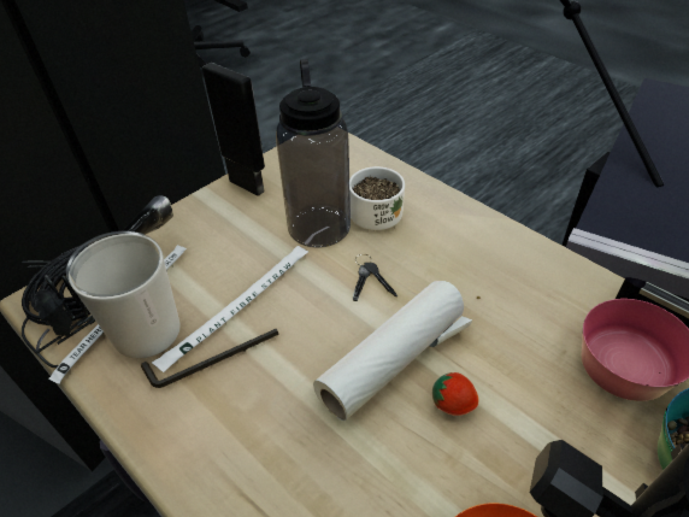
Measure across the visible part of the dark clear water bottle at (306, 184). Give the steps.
True size ≈ 8.7 cm
Edge pixels: (281, 186), (349, 182)
Size in the image = sqrt((349 - 281)^2 + (186 - 182)^2) = 68 px
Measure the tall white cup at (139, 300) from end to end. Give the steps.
True size ≈ 14.9 cm
Edge pixels: (95, 237), (171, 345)
Size in the image = sqrt((171 - 95)^2 + (345 - 237)^2) = 132 px
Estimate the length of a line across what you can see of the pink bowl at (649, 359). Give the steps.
True size ≈ 11.8 cm
Edge pixels: (640, 300), (640, 401)
Size in the image = 401 - 300 = 101 px
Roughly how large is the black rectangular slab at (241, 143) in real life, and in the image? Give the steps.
True size ≈ 19.1 cm
Edge pixels: (224, 67), (253, 193)
Size in the image = sqrt((253 - 224)^2 + (193 - 67)^2) = 129 px
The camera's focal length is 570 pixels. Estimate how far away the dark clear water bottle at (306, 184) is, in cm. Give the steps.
Distance = focal length * true size / size in the image = 570 * 8.7 / 68 = 72.9 cm
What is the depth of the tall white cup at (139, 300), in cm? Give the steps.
Distance = focal length * true size / size in the image = 570 * 14.9 / 132 = 64.3 cm
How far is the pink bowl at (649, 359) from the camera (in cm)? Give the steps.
Distance = focal length * true size / size in the image = 570 * 11.8 / 101 = 66.6 cm
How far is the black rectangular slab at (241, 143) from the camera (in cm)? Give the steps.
Distance = focal length * true size / size in the image = 570 * 19.1 / 129 = 84.4 cm
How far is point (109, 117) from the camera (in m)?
1.243
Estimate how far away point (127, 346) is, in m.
0.655
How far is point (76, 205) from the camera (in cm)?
124.9
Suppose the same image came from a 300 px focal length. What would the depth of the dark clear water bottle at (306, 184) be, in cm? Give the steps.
Distance = focal length * true size / size in the image = 300 * 8.7 / 68 = 38.4 cm
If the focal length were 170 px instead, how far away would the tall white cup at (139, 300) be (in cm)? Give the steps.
Distance = focal length * true size / size in the image = 170 * 14.9 / 132 = 19.2 cm
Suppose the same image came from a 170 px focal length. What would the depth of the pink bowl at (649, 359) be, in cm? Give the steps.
Distance = focal length * true size / size in the image = 170 * 11.8 / 101 = 19.9 cm
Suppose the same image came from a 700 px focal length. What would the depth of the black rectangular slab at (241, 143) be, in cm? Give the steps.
Distance = focal length * true size / size in the image = 700 * 19.1 / 129 = 103.6 cm
